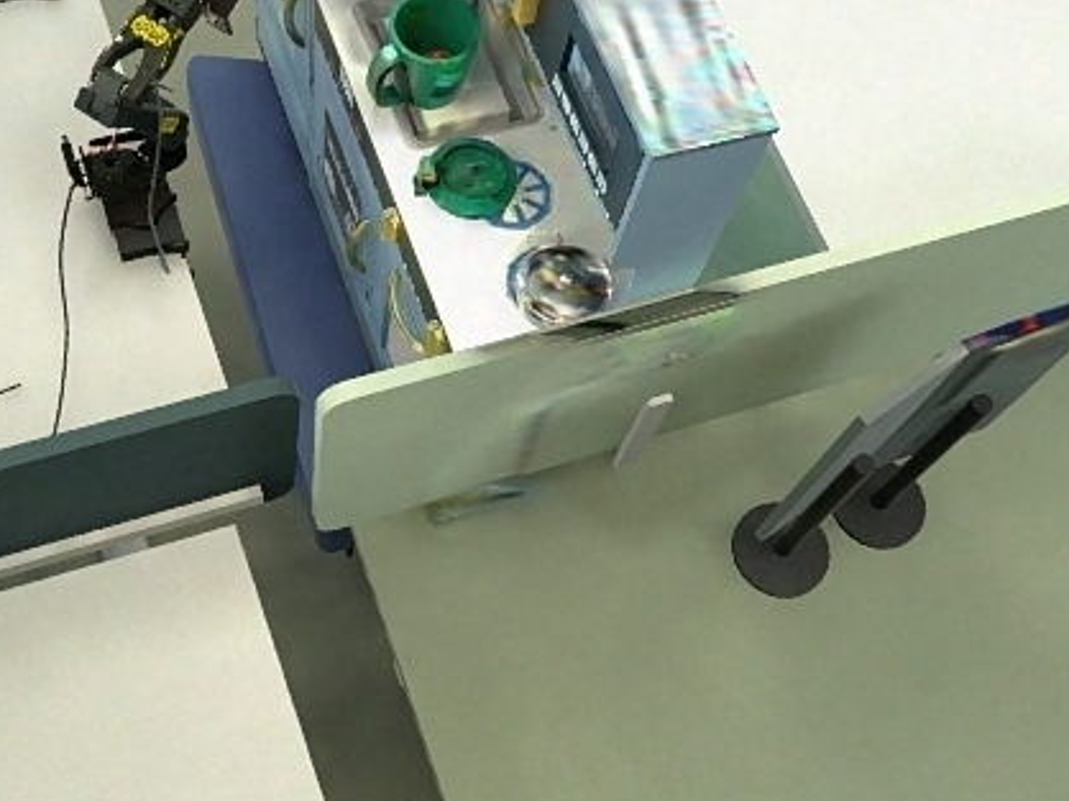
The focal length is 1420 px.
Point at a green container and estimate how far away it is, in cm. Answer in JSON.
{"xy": [425, 19], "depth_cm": 157.6}
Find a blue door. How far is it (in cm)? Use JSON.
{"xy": [282, 52], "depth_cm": 195.8}
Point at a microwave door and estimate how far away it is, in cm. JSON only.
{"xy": [584, 116], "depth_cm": 130.3}
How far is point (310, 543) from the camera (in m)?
2.320
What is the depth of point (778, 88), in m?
2.017
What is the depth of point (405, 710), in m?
2.223
